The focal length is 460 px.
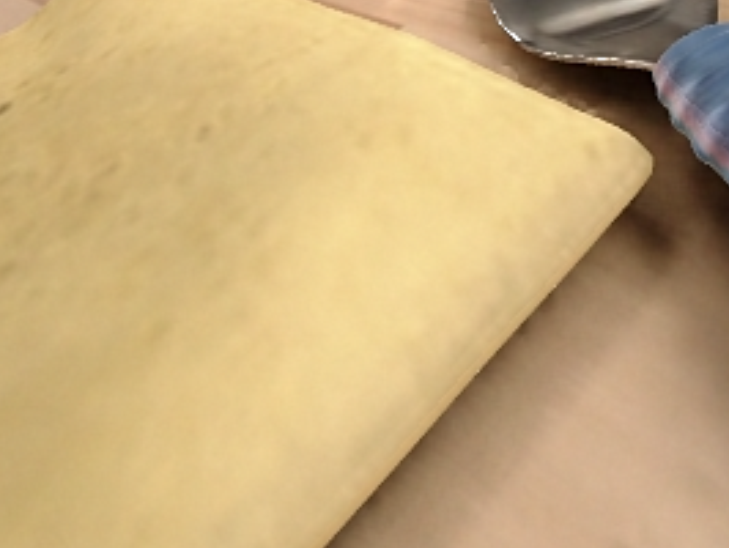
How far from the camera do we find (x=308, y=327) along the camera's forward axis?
0.128ft

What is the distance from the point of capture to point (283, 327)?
0.040m

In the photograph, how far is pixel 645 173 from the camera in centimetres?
4.0

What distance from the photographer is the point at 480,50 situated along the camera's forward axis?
2.77 inches

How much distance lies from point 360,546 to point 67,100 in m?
0.065

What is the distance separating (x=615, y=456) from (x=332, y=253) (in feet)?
0.096

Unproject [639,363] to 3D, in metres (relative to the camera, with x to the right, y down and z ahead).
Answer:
(0.025, 0.008, 0.037)

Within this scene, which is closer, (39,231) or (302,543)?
(302,543)

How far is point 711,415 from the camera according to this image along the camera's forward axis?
33mm

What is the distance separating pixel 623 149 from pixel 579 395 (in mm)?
25

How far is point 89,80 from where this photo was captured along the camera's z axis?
2.76 inches

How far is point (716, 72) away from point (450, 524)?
0.046 meters

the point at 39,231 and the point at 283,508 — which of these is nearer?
the point at 283,508

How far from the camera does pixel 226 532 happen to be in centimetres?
3.3

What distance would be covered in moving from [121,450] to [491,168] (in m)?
0.037

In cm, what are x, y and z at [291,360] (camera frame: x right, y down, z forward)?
(-0.5, 0.7, 3.8)

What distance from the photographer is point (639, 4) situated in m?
0.062

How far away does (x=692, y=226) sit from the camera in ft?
0.138

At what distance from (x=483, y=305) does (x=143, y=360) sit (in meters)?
0.027

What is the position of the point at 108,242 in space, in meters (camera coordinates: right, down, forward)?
(-0.024, -0.003, 0.051)
